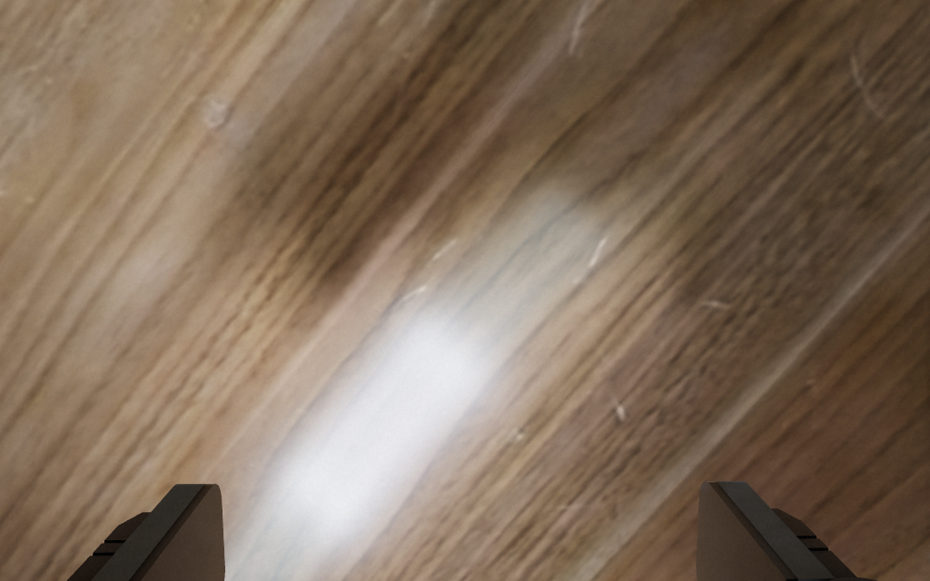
Which way should I jog the tool to line it up with point (337, 108), left or right? Answer in a sentence.
Answer:
I'd say left.
Which way should I jog the tool to line it up with point (140, 99), left or right? Answer in a sentence.
Answer:
I'd say left.
Which way should I jog the tool to line it up with point (252, 16), left or right? Answer in a sentence.
Answer:
I'd say left.
Given the gripper's current pointing direction, how far ahead of the fingertips is point (337, 108) in inches? Tell me briefly.
Answer:
Around 3.1 inches forward.
on the wrist cam picture how far up or down is point (252, 16) from where the fingers aim
I need it in inches. Tell me briefly.
Answer:
A correction of 4.1 inches up.
on the wrist cam picture how far up or down is point (337, 108) from where the fingers aim
I need it in inches. Answer in a sentence.
Answer:
Offset is 3.2 inches up.
